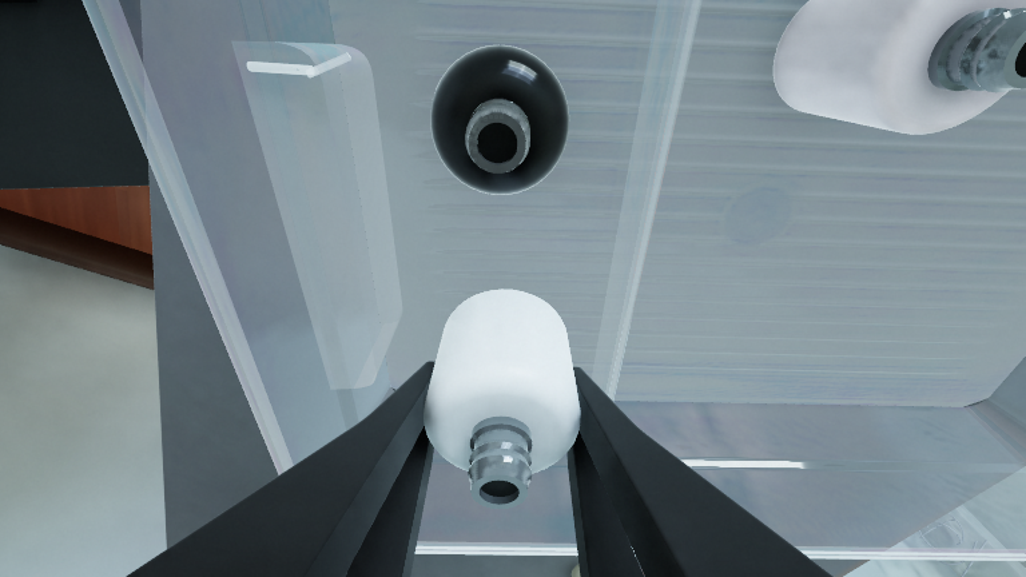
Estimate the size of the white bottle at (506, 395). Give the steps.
Actual span ≈ 4.9 cm
Edges: (479, 503), (533, 295)
Span in the image = sqrt((533 - 479)^2 + (503 - 295)^2) = 215 px
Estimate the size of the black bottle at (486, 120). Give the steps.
Actual span ≈ 3.0 cm
Edges: (430, 120), (568, 120)
Span in the image = 568 - 430 = 138 px
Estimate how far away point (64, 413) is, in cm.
63.1
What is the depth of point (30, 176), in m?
0.609
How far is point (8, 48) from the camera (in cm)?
52.5
